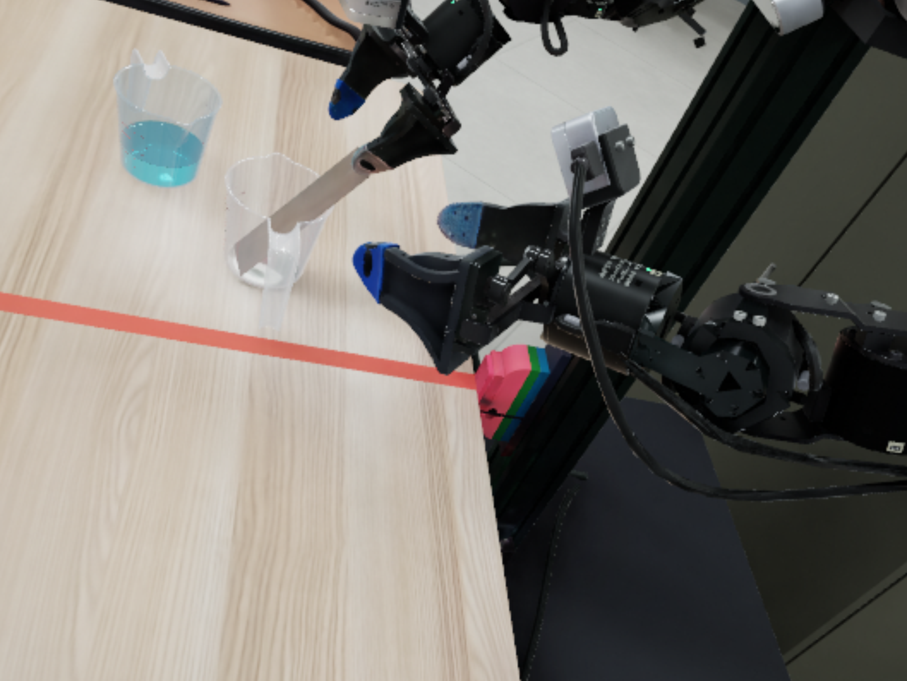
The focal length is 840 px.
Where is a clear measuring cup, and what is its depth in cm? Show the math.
Position in the image: (150, 143)
Opposite edges: (137, 181), (176, 65)
Apparent span = √((176 − 137)² + (181 − 65)²) = 122 px
Actual span ≈ 11.8 cm
Depth = focal length × actual span ÷ apparent span = 840 × 11.8 ÷ 122 = 81.2 cm
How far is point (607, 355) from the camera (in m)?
0.43
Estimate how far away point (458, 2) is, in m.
0.65
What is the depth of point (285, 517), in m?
0.60
